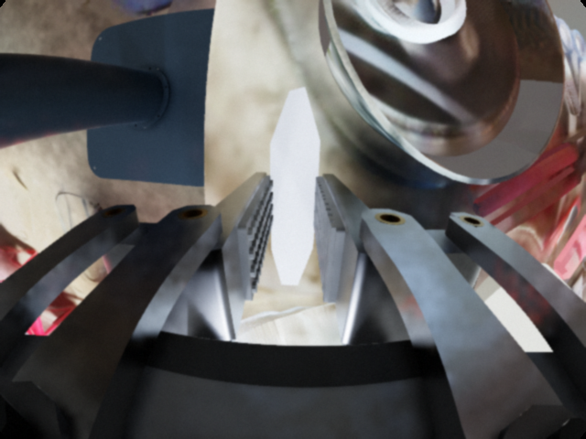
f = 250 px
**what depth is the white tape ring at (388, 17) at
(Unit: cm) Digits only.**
6.7

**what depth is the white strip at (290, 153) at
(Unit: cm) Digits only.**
9.8

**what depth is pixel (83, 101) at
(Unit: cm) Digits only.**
29.9

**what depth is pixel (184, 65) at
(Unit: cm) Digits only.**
55.2

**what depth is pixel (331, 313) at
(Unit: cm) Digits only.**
14.8

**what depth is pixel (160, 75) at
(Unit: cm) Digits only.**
54.9

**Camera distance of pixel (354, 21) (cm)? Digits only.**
8.3

